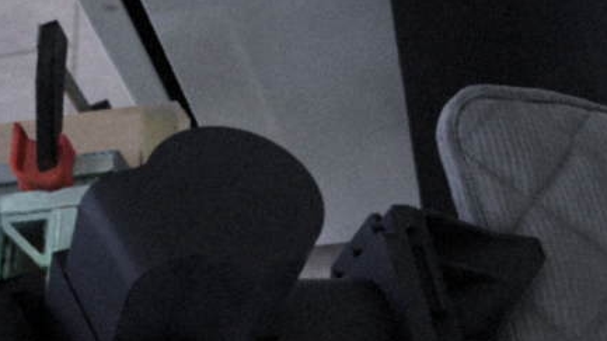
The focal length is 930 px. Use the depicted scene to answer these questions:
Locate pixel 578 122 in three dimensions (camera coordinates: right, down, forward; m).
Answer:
(0.146, -0.025, 0.497)

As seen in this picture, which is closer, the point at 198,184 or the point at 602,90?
the point at 198,184

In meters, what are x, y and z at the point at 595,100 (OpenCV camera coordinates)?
(0.189, -0.045, 0.606)

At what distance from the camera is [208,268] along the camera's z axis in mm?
263

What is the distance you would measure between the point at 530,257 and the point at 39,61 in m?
0.353

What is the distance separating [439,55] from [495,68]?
0.039 metres

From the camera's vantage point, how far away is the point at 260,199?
0.281m

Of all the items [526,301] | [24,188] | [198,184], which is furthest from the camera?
[24,188]

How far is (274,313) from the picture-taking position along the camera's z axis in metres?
0.295

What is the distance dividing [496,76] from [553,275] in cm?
22.8

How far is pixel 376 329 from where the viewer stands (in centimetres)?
34.7

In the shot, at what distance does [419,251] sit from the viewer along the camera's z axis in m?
0.372

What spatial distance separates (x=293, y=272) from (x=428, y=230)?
0.135 m

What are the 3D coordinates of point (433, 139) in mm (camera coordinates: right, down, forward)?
(85, -20, 610)

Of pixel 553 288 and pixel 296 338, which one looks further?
pixel 553 288

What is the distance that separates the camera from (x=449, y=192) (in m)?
0.589

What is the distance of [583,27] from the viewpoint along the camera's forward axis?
0.635 m

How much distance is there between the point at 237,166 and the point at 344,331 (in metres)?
0.088

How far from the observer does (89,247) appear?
0.895ft

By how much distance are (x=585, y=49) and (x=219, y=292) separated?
0.431 meters

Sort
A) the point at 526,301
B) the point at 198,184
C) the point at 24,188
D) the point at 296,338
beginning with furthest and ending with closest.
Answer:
the point at 24,188, the point at 526,301, the point at 296,338, the point at 198,184

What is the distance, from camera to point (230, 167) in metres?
0.287

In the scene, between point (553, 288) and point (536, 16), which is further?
point (536, 16)
